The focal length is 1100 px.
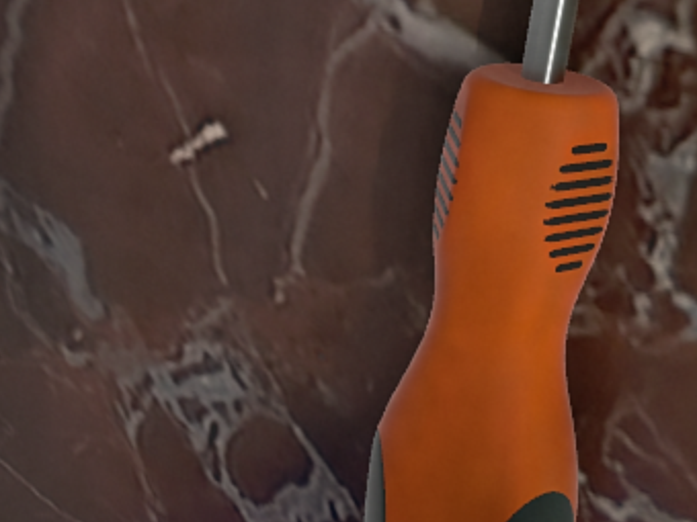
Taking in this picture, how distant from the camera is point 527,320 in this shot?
139 millimetres

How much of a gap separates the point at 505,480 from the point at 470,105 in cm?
4.9

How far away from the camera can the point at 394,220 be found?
0.165 metres

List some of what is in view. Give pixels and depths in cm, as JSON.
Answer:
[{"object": "orange screwdriver", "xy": [490, 510], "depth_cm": 14.4}]

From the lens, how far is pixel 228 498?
203 mm

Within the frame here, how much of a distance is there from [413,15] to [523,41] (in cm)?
1.6

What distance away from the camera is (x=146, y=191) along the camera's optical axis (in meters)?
0.183

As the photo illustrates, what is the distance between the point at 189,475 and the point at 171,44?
8.2 cm

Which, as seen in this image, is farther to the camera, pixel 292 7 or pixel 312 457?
pixel 312 457

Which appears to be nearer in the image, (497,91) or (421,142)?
(497,91)

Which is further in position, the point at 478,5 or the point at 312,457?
the point at 312,457

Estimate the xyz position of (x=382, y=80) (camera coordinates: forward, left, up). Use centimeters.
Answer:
(15.7, -0.5, 2.6)

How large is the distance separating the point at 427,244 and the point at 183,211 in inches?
1.69

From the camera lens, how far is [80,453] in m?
0.215

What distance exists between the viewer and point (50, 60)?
0.181 metres

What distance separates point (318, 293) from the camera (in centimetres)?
17.6

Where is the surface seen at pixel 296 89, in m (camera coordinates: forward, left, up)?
(0.164, 0.008, 0.026)

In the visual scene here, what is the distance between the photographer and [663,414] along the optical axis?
0.159 meters
